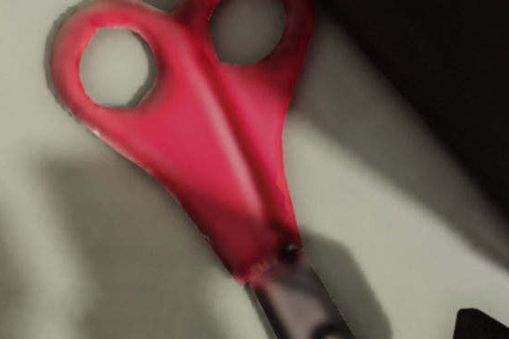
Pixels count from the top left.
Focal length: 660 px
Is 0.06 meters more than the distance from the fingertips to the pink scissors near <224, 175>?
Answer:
Yes
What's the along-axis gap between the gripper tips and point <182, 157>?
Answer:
1.2 inches
